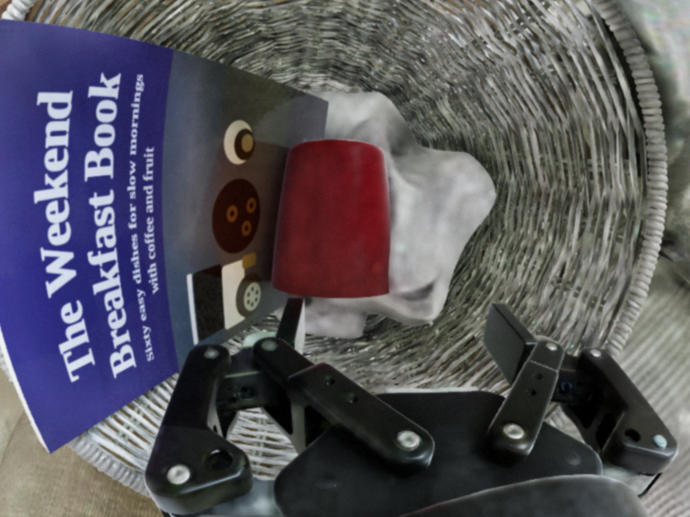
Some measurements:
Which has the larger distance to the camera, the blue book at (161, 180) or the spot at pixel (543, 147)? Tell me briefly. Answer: That would be the spot at pixel (543, 147).
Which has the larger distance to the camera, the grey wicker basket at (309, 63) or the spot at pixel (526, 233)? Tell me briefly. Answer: That would be the grey wicker basket at (309, 63).
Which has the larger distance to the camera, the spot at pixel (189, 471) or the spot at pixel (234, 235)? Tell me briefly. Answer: That would be the spot at pixel (234, 235).
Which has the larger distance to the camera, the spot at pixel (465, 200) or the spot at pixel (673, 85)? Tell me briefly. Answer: That would be the spot at pixel (465, 200).
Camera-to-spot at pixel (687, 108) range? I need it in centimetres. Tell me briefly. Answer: The depth is 8.1 cm.
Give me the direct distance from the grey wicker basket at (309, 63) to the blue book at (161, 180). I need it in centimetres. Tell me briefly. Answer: About 17.3 cm apart.
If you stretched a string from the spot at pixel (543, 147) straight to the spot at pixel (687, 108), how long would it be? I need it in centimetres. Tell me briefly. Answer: Around 8.4 cm, point to point.
